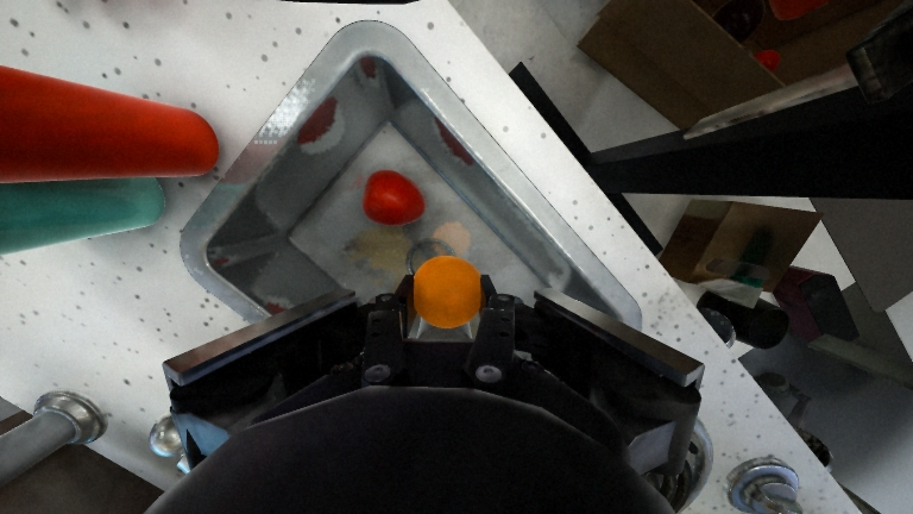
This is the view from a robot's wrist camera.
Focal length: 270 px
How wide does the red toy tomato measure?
About 44 millimeters.
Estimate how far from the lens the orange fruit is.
About 137 millimeters.
